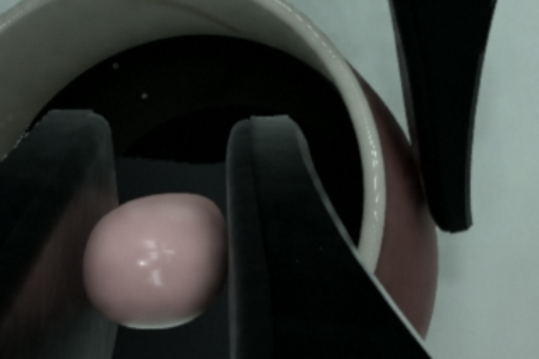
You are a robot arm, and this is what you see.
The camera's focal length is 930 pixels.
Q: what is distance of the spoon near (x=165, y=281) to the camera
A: 7.2 centimetres.
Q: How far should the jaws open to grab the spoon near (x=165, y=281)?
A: 1.2 centimetres.
